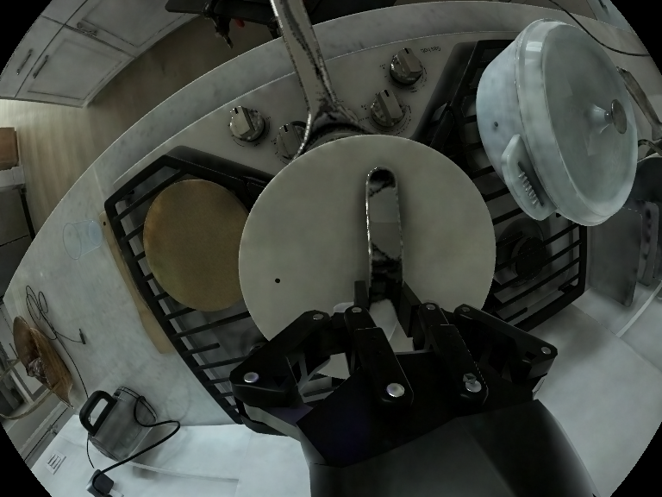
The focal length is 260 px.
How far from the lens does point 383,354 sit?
8.4cm

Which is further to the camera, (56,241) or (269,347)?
(56,241)

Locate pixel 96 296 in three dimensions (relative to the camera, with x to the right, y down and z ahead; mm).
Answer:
(-508, 104, 389)

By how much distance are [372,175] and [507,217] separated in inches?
10.25

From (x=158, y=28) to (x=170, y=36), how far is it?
0.704 feet

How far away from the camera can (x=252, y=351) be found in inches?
15.32

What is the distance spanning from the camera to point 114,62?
815mm

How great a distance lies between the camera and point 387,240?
0.150 meters

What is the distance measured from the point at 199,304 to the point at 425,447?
0.348 metres

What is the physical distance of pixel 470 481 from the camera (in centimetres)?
2.5

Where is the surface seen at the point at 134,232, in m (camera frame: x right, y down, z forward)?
(-0.290, -0.024, 0.304)

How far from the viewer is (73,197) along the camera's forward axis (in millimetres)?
330

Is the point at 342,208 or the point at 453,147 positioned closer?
the point at 342,208

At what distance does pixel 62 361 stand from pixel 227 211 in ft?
2.968

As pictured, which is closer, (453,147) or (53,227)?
(453,147)

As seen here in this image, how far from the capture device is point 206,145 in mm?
307

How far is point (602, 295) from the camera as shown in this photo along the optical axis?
341 mm
